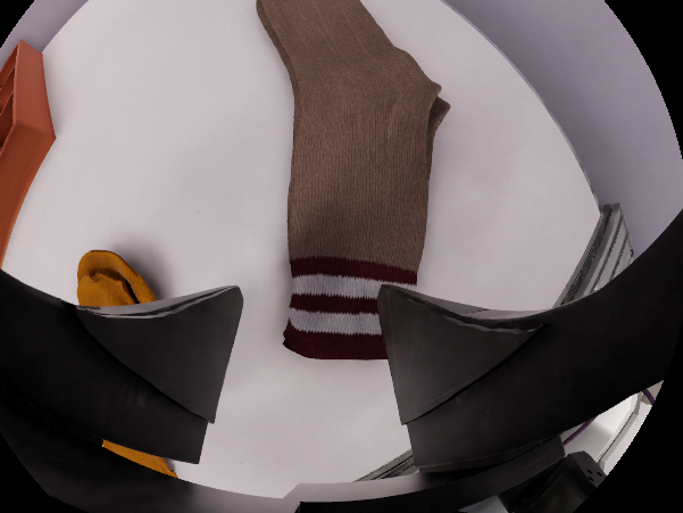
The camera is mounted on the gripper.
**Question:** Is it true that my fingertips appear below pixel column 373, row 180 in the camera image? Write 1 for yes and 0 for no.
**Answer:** 1

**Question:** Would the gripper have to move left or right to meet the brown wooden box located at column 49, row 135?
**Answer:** left

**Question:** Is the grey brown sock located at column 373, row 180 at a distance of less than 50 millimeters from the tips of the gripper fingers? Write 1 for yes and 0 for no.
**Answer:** 0

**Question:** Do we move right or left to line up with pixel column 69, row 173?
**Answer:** left

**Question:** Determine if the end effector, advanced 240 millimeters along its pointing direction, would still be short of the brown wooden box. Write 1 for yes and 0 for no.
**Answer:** 0

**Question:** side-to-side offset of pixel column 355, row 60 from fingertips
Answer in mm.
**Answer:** right 28

